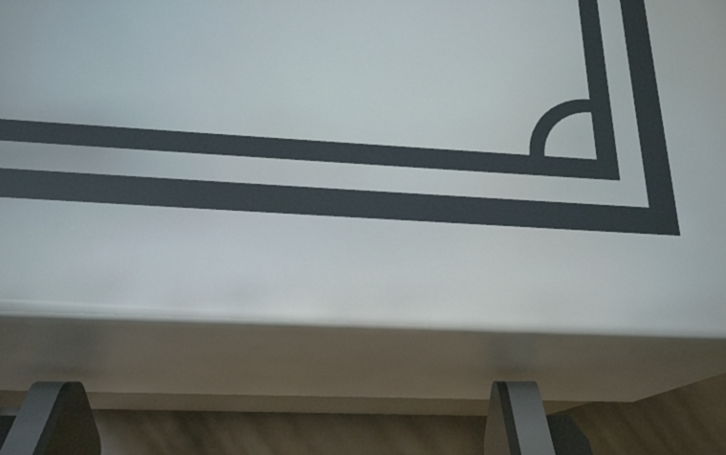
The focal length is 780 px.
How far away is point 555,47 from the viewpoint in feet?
0.395

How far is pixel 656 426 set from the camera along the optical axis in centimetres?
22.2

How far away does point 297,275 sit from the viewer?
0.102 meters

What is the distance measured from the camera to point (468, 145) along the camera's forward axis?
0.112 m

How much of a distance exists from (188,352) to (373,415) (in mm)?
105

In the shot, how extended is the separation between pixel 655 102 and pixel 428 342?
0.051 meters

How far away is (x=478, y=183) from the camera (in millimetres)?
110

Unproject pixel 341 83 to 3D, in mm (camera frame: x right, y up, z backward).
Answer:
(-3, 21, -113)

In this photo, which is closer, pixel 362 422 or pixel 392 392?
pixel 392 392

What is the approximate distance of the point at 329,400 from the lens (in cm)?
18.1

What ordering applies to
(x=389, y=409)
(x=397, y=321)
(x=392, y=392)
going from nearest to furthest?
(x=397, y=321) < (x=392, y=392) < (x=389, y=409)

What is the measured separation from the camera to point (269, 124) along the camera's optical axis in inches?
4.31

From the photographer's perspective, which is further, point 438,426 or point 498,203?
point 438,426

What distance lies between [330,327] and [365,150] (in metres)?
0.026

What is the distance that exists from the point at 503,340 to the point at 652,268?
2.3 centimetres

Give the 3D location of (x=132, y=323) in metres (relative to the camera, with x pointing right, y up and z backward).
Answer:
(-0.029, -0.012, -0.099)

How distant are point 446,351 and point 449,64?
0.043 m

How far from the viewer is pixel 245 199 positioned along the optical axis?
0.343 ft

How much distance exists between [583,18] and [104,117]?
0.074 m

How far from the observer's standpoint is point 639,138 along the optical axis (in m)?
0.116

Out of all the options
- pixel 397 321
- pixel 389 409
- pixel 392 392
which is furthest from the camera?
pixel 389 409

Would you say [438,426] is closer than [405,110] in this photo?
No

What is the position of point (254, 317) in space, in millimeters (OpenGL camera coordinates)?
(-14, -11, -99)
